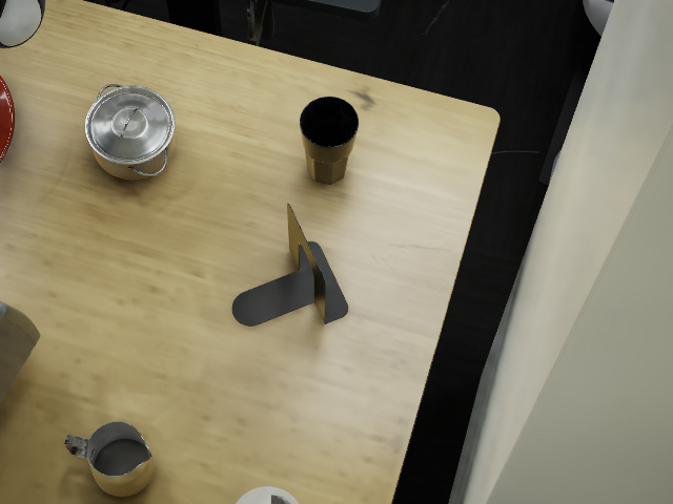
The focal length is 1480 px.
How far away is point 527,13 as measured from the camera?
297.1 centimetres

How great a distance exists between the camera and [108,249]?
6.497ft

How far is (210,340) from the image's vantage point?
6.332ft

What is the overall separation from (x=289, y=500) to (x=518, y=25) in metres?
1.416

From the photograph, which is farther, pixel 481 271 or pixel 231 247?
pixel 481 271

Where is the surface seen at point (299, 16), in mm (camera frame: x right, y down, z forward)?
(-75, -472, 2958)

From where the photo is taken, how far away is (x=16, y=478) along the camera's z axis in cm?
185.0

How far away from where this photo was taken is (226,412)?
6.203ft

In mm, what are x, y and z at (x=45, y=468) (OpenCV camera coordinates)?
(-365, 272, 1855)

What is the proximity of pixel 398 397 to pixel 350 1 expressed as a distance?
0.597 m

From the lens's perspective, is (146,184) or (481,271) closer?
(146,184)

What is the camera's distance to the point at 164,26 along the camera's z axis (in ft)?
6.973

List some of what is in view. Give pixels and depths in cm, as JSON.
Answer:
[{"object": "silver pot lid", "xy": [118, 130], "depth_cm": 198.6}, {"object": "black metal bookend", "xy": [272, 300], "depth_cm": 195.2}, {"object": "metal pitcher", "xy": [109, 445], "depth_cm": 186.7}, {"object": "black plastic cup", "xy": [338, 126], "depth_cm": 198.3}]

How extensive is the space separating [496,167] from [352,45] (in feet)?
1.256

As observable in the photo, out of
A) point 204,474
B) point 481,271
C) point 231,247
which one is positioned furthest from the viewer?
point 481,271

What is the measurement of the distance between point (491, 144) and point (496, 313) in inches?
28.16

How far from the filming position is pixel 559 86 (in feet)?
9.536

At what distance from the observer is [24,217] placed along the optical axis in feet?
6.552
